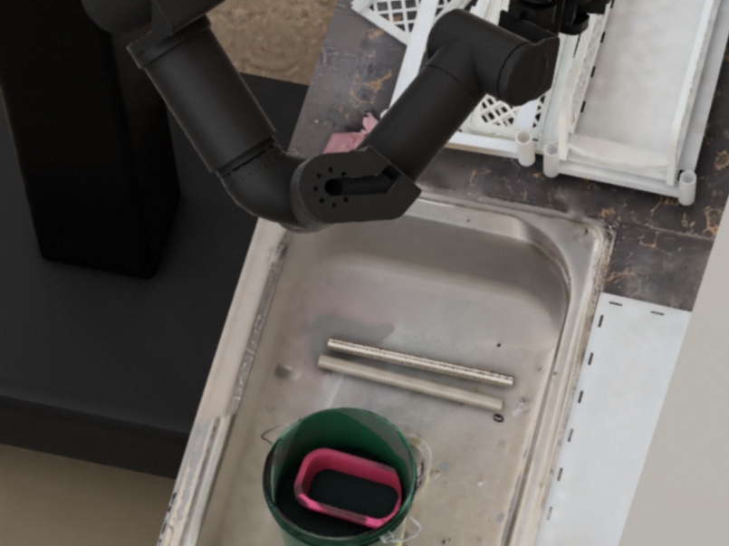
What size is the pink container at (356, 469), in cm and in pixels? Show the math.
True size ≈ 12.5 cm
Opposite edges: (298, 472), (401, 502)
Size in the image = √((401 - 298)² + (502 - 472)²) = 107 px
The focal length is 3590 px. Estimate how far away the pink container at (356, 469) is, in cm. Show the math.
Depth = focal length × true size / size in the image = 3590 × 12.5 / 107 = 419.4 cm
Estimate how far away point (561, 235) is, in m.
4.375
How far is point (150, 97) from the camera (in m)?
4.634
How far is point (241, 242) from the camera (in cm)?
490.7
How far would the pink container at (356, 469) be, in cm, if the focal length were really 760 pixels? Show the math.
Depth = focal length × true size / size in the image = 760 × 12.5 / 107 = 88.8 cm
